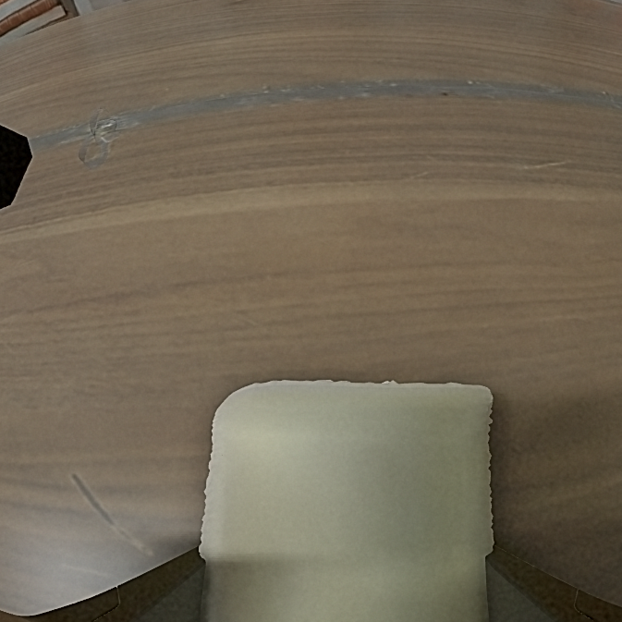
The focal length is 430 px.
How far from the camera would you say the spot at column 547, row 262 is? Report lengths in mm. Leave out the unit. 145
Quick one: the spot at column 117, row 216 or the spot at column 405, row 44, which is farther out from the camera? spot at column 405, row 44
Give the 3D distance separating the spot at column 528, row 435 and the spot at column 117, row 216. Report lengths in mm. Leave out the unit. 179
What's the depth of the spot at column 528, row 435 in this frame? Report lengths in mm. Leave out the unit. 114
